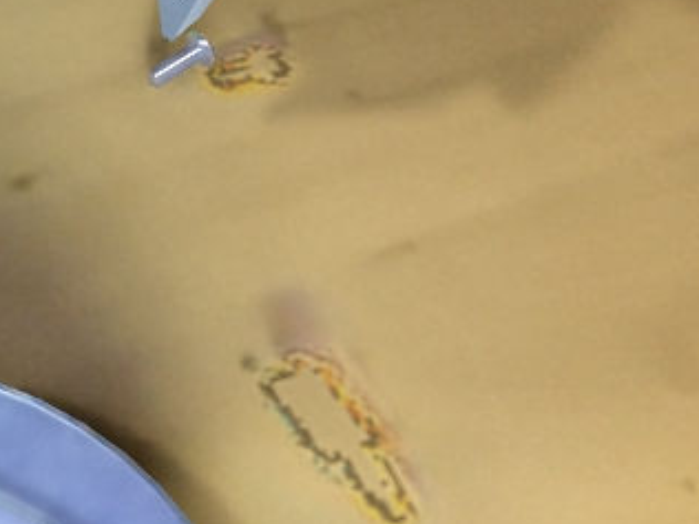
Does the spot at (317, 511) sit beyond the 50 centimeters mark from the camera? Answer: no
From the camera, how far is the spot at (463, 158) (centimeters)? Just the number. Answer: 27.9
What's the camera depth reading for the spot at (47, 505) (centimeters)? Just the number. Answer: 23.1
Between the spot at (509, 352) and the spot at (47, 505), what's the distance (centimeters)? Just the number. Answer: 6.5
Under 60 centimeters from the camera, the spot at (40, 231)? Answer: yes
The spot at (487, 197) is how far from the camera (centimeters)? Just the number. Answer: 27.5
